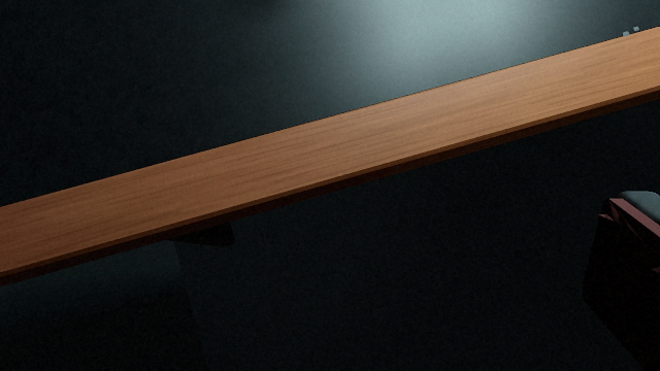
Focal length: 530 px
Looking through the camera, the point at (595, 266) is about 3.0 in away.
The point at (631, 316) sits 2.7 in from the camera.
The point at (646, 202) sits 2.8 in from the camera.
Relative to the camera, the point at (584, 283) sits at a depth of 3.1 in.
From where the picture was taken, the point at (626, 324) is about 2.7 in away.
